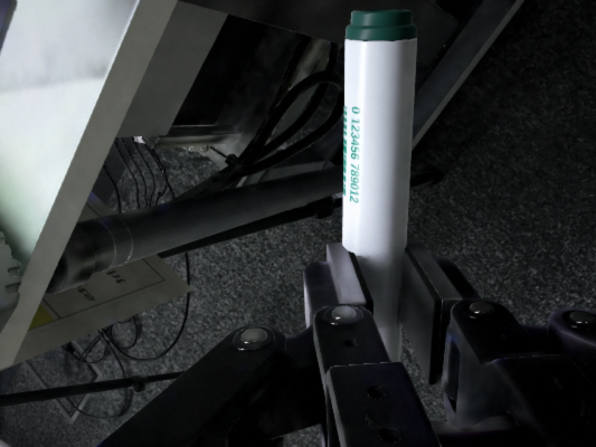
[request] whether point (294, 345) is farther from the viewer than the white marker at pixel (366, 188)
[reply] no
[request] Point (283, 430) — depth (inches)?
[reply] 4.3 inches or so.
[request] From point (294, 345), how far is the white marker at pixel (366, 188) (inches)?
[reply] Looks like 1.7 inches.
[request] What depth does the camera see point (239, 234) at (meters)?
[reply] Close to 0.691 meters.
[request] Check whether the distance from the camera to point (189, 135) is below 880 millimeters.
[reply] yes
